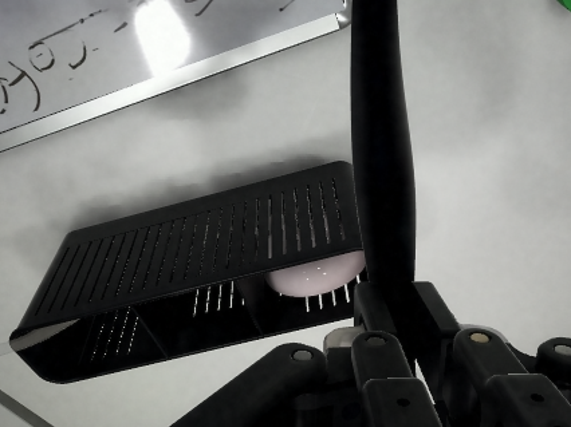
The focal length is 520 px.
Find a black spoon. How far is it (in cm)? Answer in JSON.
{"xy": [392, 259], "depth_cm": 16.8}
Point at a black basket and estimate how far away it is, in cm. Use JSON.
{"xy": [217, 222], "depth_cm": 38.7}
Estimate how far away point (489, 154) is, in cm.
42.0
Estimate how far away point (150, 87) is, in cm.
35.0
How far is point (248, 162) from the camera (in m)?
0.408
